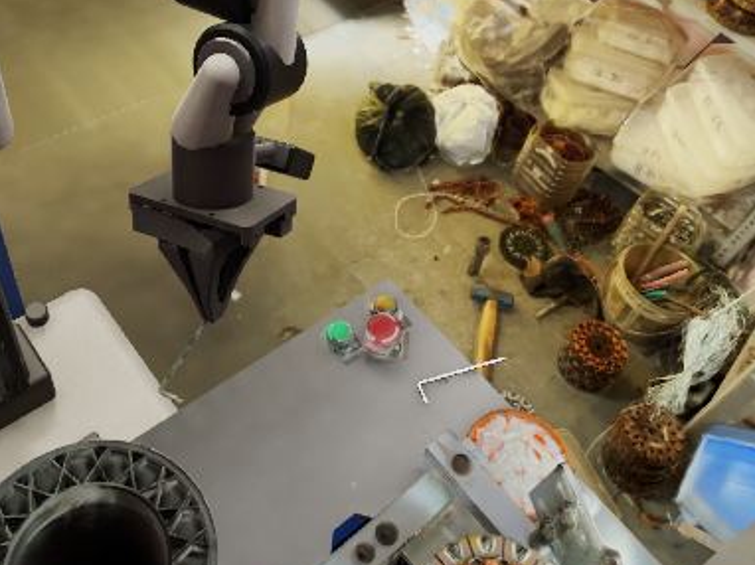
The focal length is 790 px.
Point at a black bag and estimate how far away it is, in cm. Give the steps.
Position in the image: (394, 141)
Endpoints: (402, 85), (402, 169)
Span in pixels = 169 - 85 = 84 px
True span ≈ 22.2 cm
Depth = focal length * true span / span in pixels = 790 * 22.2 / 84 = 208.8 cm
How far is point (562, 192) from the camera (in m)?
2.033
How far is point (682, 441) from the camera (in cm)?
157.4
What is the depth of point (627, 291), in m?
1.766
